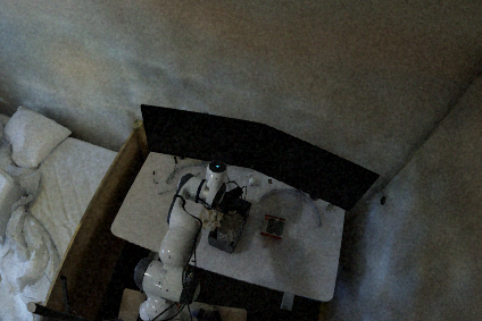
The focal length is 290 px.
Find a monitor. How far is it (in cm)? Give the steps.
Location: (238, 145)
Opposite edges: (147, 142), (254, 156)
Size in pixels = √((254 − 147)² + (156 − 142)²) = 108 px
Real size ≈ 60.6 cm
Depth = focal length × real size / size in pixels = 290 × 60.6 / 108 = 162.7 cm
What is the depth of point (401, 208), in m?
1.45
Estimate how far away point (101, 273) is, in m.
1.65
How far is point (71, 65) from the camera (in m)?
1.49
